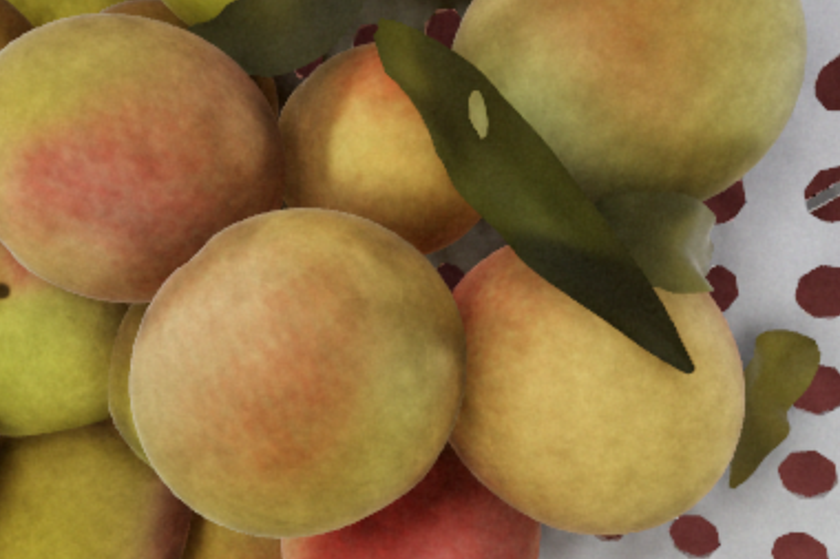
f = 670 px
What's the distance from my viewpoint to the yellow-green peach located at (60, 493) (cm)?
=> 14.9
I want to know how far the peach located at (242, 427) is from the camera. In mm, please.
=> 95
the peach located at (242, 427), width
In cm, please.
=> 5.3
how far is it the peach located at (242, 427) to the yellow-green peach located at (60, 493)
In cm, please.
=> 7.8
